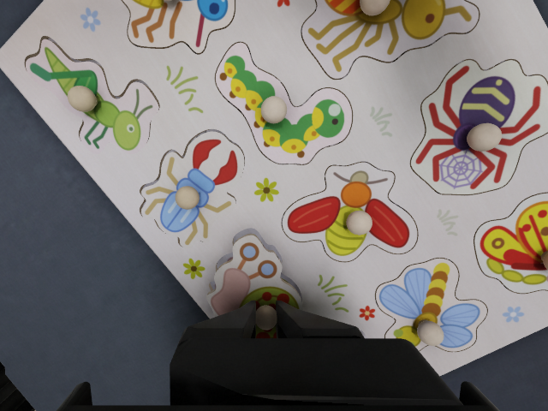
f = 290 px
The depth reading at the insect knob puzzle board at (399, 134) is 0.146 metres.
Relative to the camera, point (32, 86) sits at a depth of 0.148 metres.
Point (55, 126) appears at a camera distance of 0.152 metres.
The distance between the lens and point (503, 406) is 0.188 metres.
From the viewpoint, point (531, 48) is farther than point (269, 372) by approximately 0.060 metres.
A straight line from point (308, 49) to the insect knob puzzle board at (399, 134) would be 0.061 metres long.
